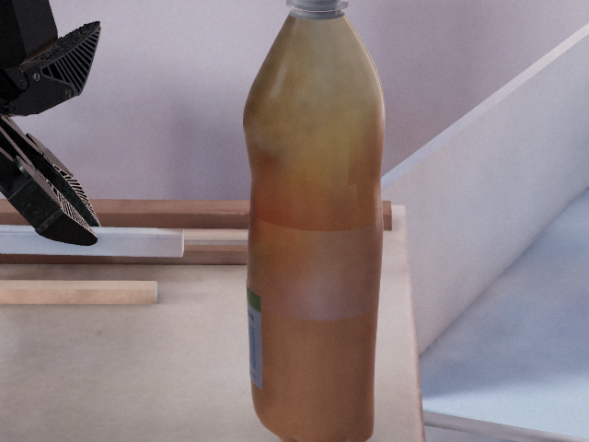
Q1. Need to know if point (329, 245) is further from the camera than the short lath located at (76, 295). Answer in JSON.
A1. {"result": false}

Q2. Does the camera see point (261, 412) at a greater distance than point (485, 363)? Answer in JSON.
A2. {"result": false}

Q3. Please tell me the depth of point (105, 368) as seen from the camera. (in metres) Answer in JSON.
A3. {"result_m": 1.49}

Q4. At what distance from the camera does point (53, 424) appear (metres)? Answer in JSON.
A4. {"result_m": 1.40}

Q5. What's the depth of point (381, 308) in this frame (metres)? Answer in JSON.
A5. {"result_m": 1.60}

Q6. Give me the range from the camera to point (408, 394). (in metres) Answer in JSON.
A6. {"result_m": 1.45}

